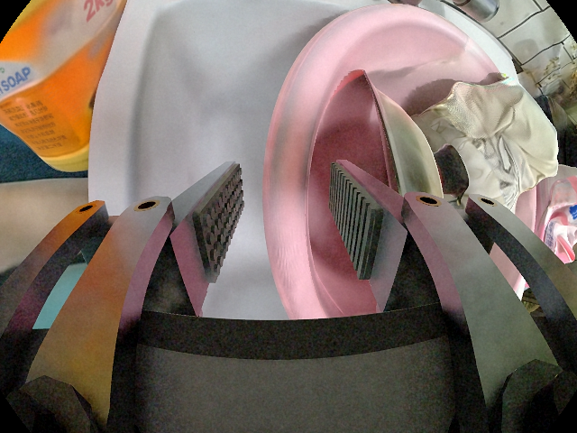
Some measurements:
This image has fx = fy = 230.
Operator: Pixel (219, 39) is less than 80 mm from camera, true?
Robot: Nope.
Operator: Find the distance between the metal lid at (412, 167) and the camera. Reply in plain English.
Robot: It's about 112 mm away.
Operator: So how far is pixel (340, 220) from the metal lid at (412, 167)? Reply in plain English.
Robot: It's about 61 mm.
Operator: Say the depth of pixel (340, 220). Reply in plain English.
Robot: It's roughly 86 mm from the lens.
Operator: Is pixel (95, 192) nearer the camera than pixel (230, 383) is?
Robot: Nope.
